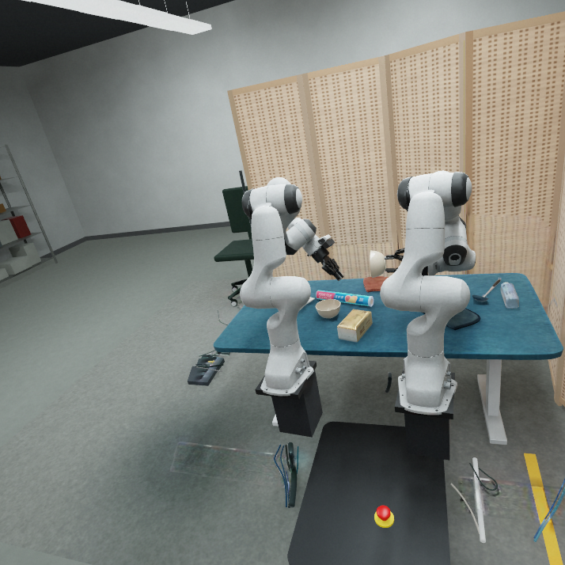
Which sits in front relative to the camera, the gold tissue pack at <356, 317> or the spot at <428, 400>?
The spot at <428, 400>.
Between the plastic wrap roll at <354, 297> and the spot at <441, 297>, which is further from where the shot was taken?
The plastic wrap roll at <354, 297>.
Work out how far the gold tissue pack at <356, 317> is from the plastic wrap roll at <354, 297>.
25 cm.
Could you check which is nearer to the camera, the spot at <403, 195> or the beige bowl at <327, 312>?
The spot at <403, 195>.
